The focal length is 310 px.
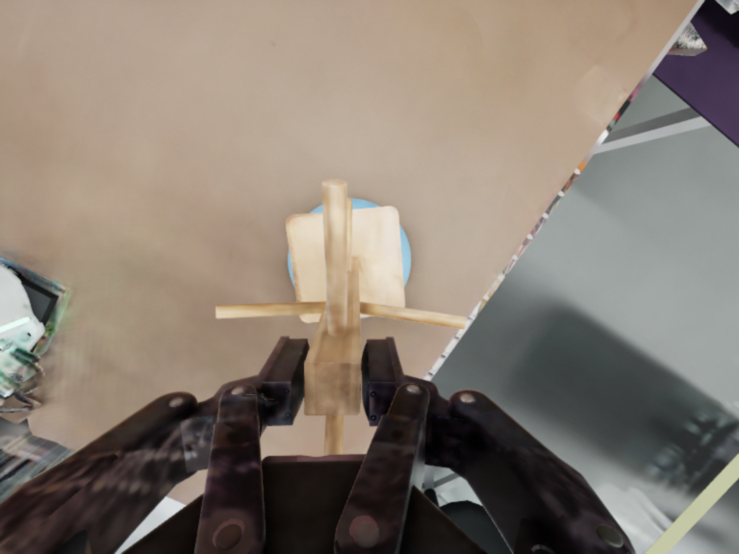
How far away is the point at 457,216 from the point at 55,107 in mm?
607

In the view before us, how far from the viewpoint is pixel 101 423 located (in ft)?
1.803

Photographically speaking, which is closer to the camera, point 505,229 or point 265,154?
point 265,154

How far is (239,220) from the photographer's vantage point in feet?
1.598

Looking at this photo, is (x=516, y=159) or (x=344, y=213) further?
(x=516, y=159)

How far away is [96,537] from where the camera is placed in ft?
0.254

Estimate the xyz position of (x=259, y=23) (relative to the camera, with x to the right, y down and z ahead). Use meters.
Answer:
(-0.152, -0.351, 0.434)

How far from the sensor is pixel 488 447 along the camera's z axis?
0.304 feet

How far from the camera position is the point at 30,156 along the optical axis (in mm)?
459

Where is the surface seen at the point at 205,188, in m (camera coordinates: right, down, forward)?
(-0.249, -0.135, 0.476)

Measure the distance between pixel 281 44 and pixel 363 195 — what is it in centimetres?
23.5

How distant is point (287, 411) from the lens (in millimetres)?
127

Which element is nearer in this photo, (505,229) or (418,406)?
(418,406)

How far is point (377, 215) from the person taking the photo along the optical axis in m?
0.443

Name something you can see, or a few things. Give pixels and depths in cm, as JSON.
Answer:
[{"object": "light wooden mug rack", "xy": [350, 250], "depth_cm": 31.4}]

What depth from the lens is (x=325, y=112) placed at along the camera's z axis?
0.460 meters

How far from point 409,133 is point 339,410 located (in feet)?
1.432

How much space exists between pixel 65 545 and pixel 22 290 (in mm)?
617
